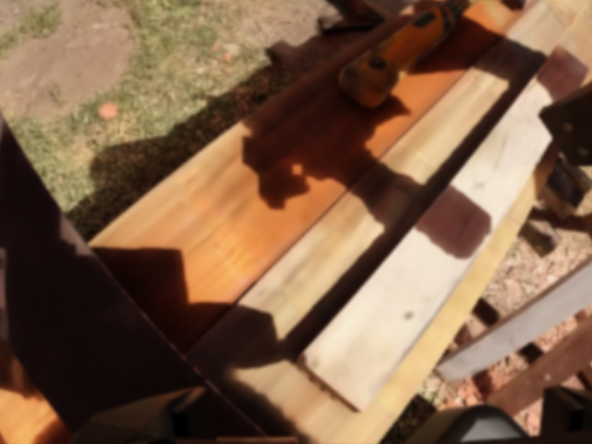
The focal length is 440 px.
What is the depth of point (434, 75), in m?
0.406
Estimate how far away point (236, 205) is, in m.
0.289
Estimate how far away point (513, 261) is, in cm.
111.3
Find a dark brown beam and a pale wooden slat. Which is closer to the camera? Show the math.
Dark brown beam: at (78, 333), depth ~ 16.0 cm
Pale wooden slat: at (456, 215), depth ~ 30.1 cm
Comparison: 16.0 < 30.1
Closer to the camera: dark brown beam
